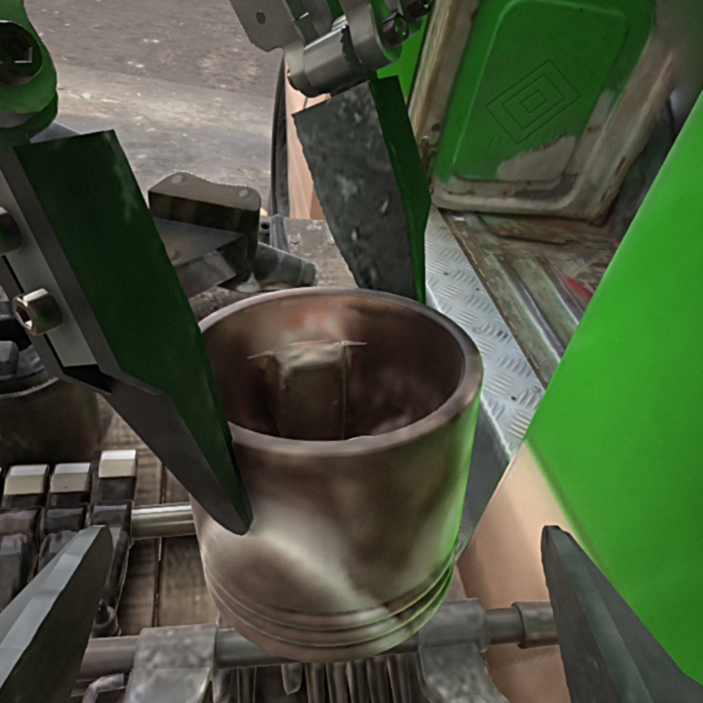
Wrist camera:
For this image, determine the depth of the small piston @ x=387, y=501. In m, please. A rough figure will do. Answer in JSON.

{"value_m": 0.09}

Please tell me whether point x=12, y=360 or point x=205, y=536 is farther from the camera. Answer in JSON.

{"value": "point x=12, y=360"}

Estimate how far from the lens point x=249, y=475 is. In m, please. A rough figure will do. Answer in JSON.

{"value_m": 0.08}

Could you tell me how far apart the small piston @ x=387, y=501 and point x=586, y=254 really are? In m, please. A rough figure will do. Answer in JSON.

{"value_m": 0.83}

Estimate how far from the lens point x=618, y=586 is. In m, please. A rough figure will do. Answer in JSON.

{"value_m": 0.21}

